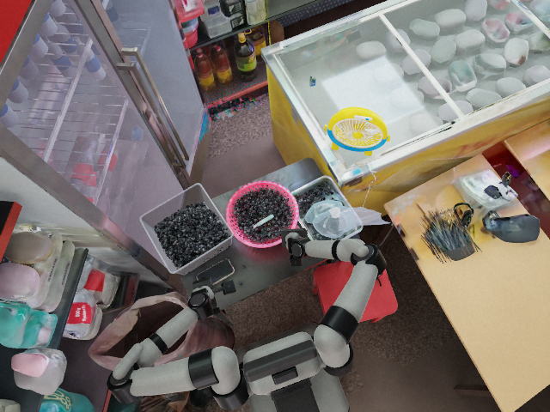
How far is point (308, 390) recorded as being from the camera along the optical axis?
3.669ft

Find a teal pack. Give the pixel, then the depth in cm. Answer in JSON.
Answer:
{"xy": [41, 333], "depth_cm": 144.5}

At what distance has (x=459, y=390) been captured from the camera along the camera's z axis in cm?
214.3

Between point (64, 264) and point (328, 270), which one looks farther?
point (328, 270)

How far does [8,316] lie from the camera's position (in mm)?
1342

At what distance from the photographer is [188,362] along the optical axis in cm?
101.5

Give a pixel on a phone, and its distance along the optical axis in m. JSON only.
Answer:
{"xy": [220, 268], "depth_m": 1.750}

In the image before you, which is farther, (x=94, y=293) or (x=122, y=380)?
(x=94, y=293)

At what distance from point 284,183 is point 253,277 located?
46.8 cm

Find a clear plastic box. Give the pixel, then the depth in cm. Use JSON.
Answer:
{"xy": [166, 209], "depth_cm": 178.4}

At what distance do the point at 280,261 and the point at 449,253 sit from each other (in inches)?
32.86

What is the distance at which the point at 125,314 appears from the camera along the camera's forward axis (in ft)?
5.571

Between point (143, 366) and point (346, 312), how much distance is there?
1.872 ft

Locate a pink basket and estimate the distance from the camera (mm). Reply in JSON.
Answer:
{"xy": [274, 184], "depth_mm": 1807}

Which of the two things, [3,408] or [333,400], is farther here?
[333,400]

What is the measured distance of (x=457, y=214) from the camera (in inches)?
78.05

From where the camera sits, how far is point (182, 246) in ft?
5.465

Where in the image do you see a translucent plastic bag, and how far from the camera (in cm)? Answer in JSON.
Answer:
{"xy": [338, 221], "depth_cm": 174.0}

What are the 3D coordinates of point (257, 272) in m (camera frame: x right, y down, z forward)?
(-0.076, 0.286, 1.748)

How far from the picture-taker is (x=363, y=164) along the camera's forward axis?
1784 mm

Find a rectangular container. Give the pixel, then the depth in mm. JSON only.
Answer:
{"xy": [334, 187], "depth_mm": 1860}

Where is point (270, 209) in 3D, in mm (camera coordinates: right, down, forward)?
(-21, 13, 1804)

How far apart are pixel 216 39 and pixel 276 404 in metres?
2.168
